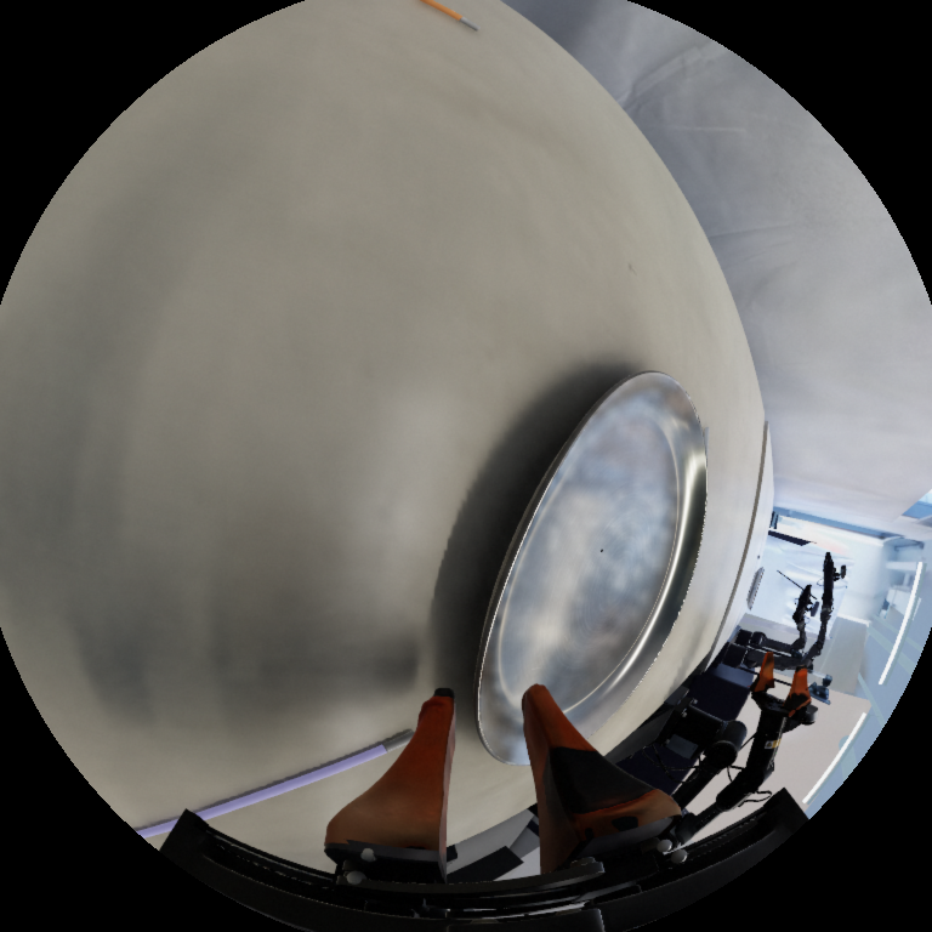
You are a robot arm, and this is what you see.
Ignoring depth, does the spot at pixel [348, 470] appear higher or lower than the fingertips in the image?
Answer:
higher
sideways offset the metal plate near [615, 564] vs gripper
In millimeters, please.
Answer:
84 millimeters to the right
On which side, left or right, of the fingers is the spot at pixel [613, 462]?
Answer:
right
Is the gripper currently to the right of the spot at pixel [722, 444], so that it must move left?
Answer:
no
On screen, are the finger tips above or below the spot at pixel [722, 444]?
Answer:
below
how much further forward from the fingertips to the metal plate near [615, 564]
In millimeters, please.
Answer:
approximately 89 millimeters
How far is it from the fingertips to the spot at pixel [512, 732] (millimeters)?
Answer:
approximately 82 millimeters
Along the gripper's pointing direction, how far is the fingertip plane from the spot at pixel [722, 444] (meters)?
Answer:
approximately 0.25 meters
